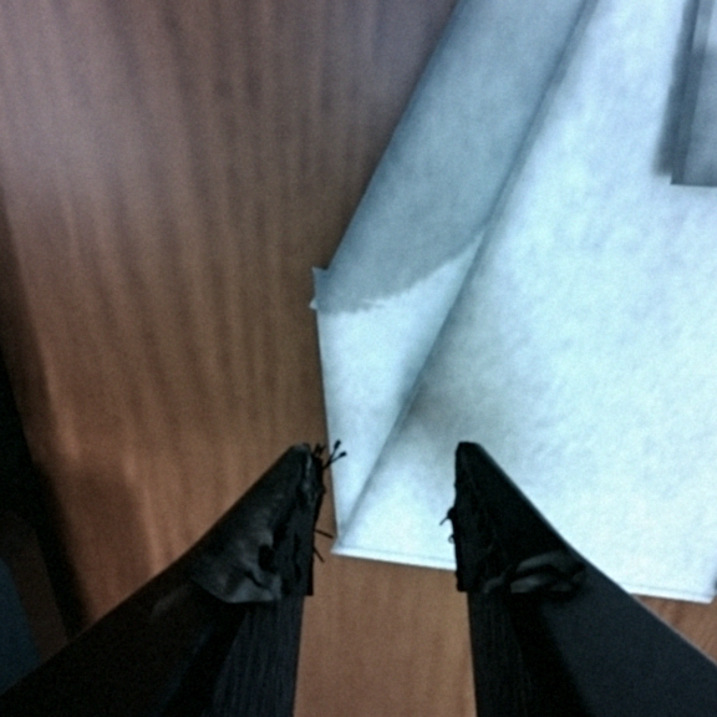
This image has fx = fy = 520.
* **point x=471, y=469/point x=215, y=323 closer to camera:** Point x=471, y=469.
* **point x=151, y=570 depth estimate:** 17.3 centimetres.
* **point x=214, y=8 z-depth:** 9.2 centimetres.
